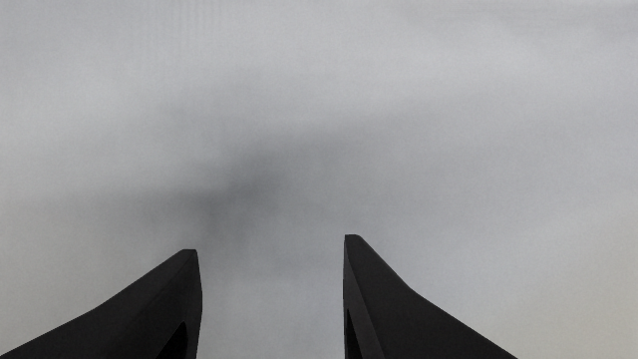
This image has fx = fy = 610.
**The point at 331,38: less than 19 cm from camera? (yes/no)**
Yes

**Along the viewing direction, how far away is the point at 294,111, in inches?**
6.0 in

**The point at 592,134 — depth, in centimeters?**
14.7 cm

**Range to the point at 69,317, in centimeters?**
22.4 cm

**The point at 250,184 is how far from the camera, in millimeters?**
176 mm

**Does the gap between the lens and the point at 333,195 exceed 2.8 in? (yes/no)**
Yes

